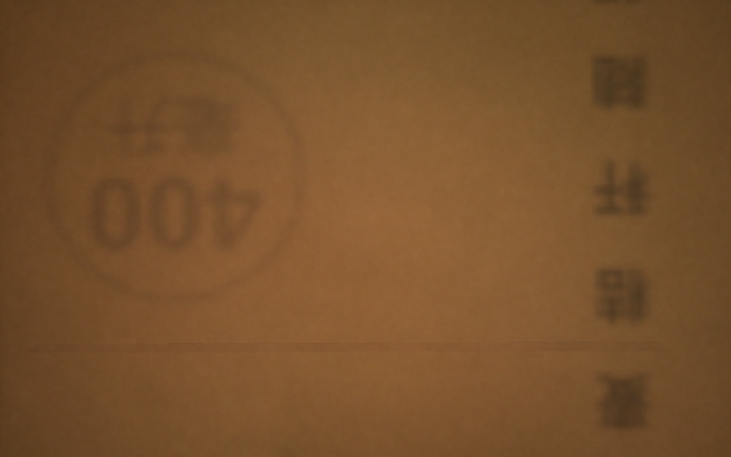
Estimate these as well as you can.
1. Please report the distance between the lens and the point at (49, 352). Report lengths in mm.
66
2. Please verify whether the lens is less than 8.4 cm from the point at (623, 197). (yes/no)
yes
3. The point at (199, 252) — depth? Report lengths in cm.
6.5
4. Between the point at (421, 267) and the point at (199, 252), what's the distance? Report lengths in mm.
18
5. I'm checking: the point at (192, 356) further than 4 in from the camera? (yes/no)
no
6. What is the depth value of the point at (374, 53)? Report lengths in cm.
6.5
